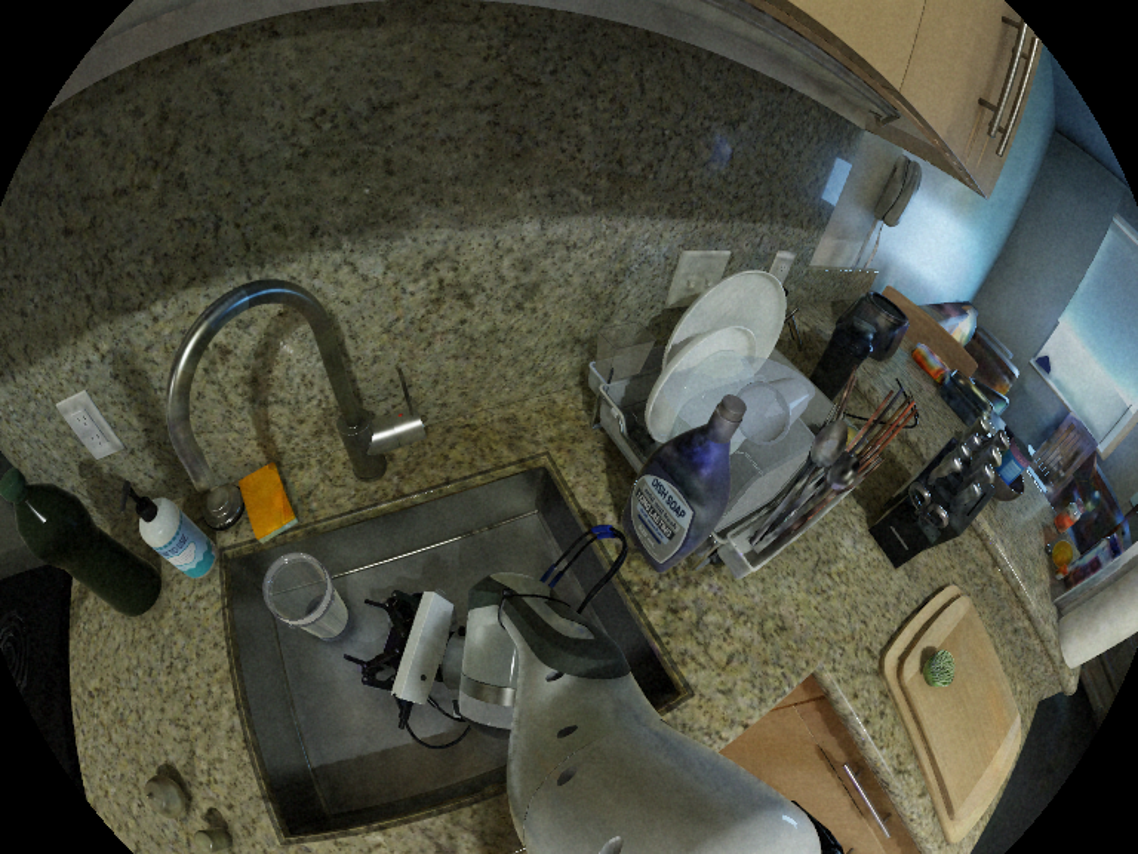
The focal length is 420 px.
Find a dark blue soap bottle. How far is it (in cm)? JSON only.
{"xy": [701, 487], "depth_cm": 40.4}
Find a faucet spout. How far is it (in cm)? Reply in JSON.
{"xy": [190, 343], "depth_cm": 23.1}
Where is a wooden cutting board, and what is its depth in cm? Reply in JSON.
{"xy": [900, 706], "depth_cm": 39.0}
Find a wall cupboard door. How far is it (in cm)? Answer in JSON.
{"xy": [912, 97], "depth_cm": 18.2}
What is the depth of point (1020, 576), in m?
0.444
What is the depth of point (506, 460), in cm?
62.7
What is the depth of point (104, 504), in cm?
37.4
